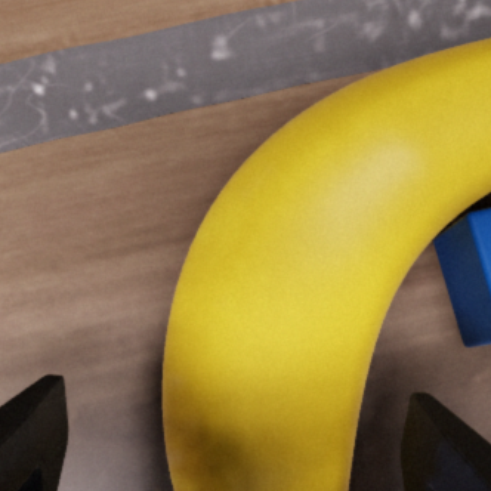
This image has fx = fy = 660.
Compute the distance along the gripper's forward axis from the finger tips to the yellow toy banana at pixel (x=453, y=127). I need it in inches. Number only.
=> 1.2
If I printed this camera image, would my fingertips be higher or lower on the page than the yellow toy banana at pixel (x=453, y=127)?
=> lower
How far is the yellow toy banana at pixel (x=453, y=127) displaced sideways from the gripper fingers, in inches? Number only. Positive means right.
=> 1.5
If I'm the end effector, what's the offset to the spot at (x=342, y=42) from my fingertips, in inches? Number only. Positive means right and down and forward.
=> 1.0, -1.8, 3.1
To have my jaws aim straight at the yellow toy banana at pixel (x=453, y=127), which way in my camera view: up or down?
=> up
